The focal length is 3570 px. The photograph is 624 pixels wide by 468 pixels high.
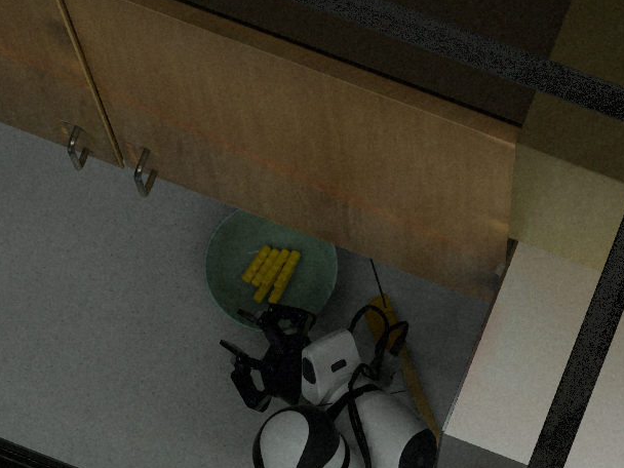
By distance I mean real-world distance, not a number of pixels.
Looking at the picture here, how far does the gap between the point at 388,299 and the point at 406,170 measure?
996mm

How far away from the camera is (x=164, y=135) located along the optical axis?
3759 millimetres

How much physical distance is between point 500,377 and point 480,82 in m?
0.45

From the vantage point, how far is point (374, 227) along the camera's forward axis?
12.454 feet

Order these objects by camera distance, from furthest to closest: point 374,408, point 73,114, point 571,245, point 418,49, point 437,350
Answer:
1. point 437,350
2. point 374,408
3. point 73,114
4. point 571,245
5. point 418,49

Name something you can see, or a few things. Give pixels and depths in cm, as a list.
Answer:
- wooden cabinet door [158, 74]: 348.6 cm

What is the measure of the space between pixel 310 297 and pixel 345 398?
303 mm

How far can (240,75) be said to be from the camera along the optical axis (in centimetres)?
335.5

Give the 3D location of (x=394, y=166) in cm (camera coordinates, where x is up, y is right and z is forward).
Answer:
(6.5, 8.0, 347.7)

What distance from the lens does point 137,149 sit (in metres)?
3.88

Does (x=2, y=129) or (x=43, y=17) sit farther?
(x=2, y=129)

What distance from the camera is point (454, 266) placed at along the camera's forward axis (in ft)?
12.57

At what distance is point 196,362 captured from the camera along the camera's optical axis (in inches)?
175.45

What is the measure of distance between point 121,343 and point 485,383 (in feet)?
3.24

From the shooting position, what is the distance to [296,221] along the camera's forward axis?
3.93 meters

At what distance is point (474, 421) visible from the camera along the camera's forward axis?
11.680ft

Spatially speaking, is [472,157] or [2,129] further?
[2,129]

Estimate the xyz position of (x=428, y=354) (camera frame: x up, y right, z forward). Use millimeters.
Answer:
(-150, 145, 4448)
